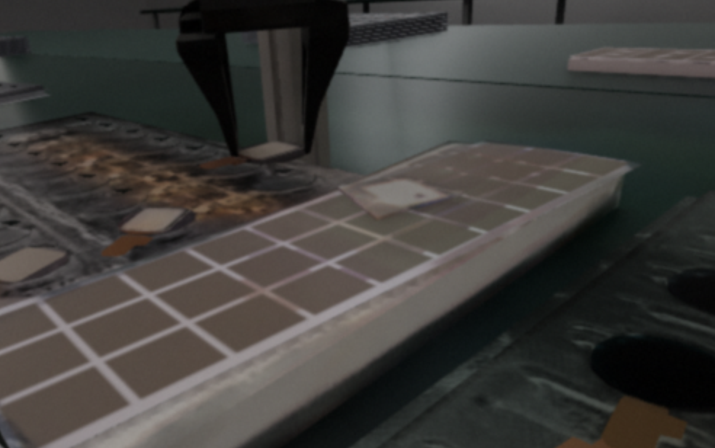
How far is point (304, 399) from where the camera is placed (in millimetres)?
186

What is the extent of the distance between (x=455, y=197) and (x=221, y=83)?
13.0 cm

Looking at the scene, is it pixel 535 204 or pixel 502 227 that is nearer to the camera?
pixel 502 227

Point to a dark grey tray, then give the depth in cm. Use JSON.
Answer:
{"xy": [535, 389], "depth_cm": 20.2}

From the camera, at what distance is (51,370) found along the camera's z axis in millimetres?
169

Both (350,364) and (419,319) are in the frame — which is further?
(419,319)

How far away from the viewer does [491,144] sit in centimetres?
39.4

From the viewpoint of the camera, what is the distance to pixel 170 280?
226mm

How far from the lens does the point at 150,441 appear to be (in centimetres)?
14.5

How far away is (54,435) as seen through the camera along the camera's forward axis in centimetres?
14.3

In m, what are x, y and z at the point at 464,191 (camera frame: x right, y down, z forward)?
(0.050, -0.015, 0.314)

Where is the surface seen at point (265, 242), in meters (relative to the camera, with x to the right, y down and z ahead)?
(-0.042, 0.008, 0.259)

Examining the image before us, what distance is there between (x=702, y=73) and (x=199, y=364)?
73.8 cm

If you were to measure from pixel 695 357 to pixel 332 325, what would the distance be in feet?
0.403

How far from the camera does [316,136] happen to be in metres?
0.436

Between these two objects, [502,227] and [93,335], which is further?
[502,227]

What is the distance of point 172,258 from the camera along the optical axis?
0.245 meters

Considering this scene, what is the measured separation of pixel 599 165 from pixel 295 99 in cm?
19.0
